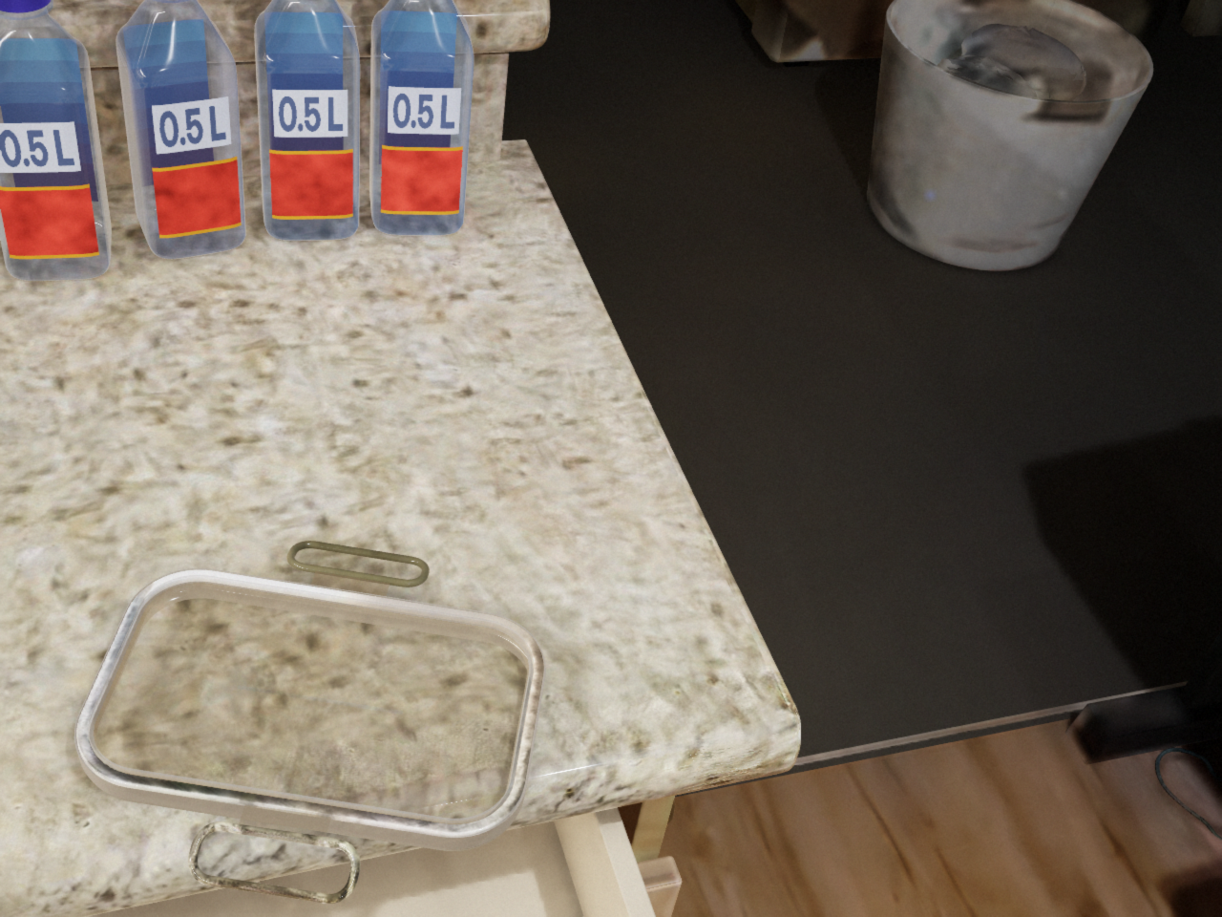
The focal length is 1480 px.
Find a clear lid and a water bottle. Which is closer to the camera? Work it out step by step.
Clear lid: pixel (426, 799), depth ≈ 61.2 cm
Water bottle: pixel (192, 209), depth ≈ 84.3 cm
Depths: 61.2 < 84.3
Answer: clear lid
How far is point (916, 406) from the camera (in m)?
2.197
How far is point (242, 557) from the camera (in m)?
0.709
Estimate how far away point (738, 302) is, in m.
2.328
